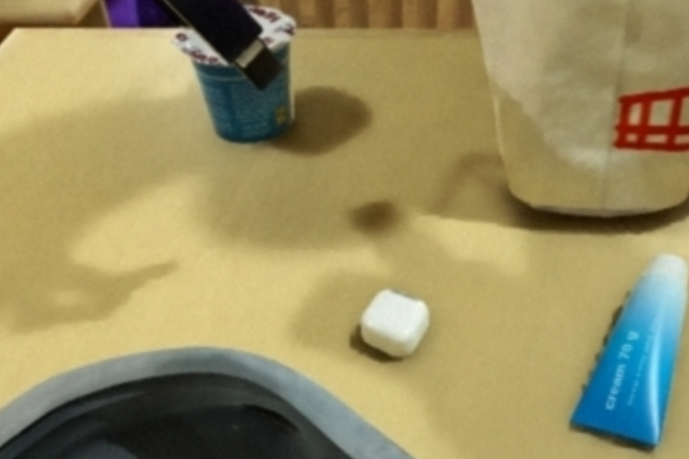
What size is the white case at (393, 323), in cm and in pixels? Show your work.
Physical size ≈ 4.2 cm
Edge pixels: (382, 350), (407, 294)
Size in the image = √((407 − 382)² + (350 − 294)²) = 61 px
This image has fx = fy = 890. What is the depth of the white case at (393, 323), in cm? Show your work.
Distance from the camera = focal length × physical size ÷ size in the image = 890 × 4.2 ÷ 61 = 61.3 cm
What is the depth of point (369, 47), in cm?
85.7
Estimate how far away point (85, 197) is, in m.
0.729
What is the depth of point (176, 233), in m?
0.683
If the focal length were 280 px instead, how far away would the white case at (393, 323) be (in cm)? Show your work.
Distance from the camera = focal length × physical size ÷ size in the image = 280 × 4.2 ÷ 61 = 19.3 cm
